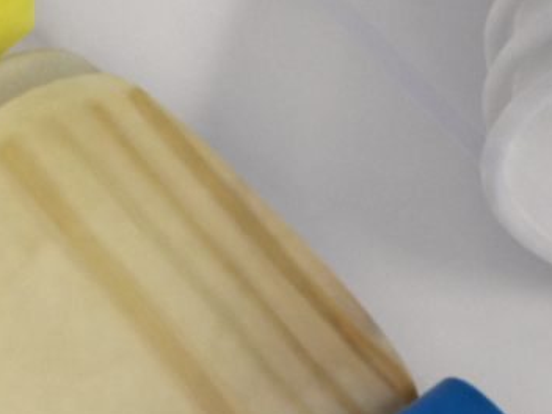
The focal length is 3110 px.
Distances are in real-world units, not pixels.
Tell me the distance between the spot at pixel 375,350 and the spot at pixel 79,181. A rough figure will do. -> Roughly 2 inches.
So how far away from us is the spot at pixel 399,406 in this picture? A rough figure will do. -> Somewhere near 18 inches.
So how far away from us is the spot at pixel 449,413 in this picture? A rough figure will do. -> Roughly 17 inches from the viewpoint.
